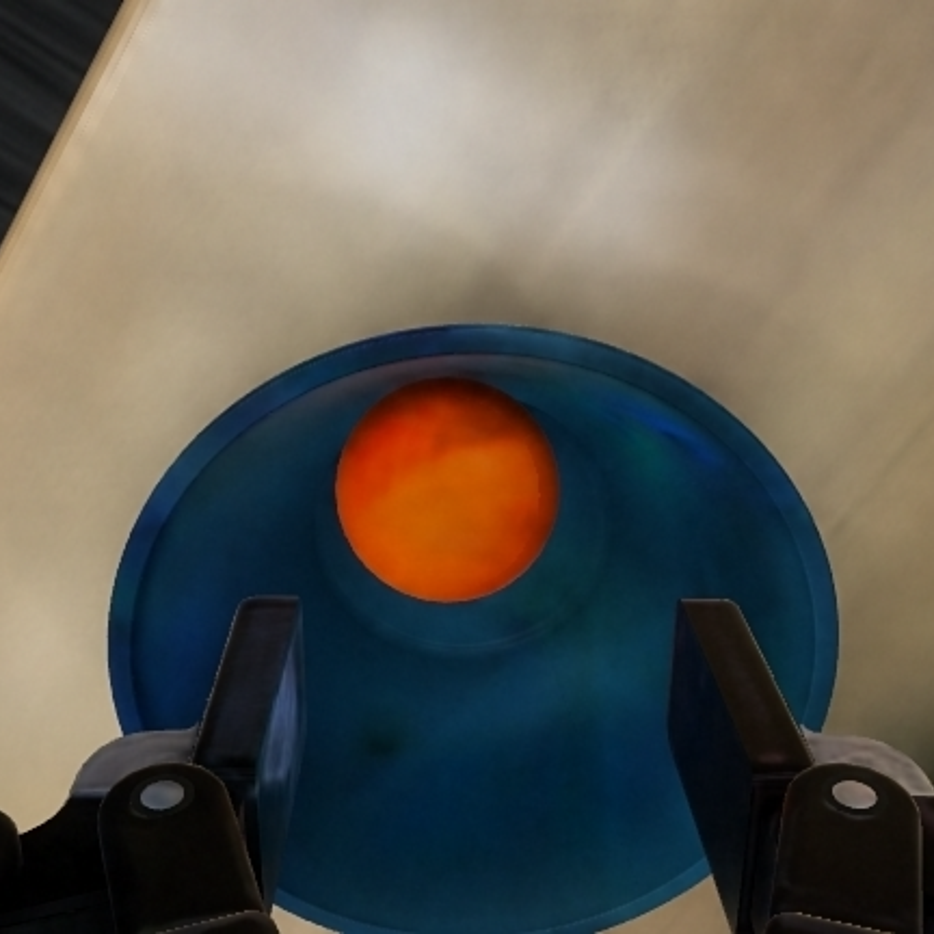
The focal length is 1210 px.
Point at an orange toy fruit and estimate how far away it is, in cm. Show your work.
Location: (452, 476)
Endpoints: (397, 590), (497, 389)
Apparent size = √((497 − 397)² + (590 − 389)²) = 225 px
Physical size ≈ 3.7 cm
Distance from the camera = focal length × physical size ÷ apparent size = 1210 × 3.7 ÷ 225 = 19.9 cm
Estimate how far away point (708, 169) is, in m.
0.223
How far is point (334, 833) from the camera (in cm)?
22.9
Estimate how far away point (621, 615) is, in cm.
24.5
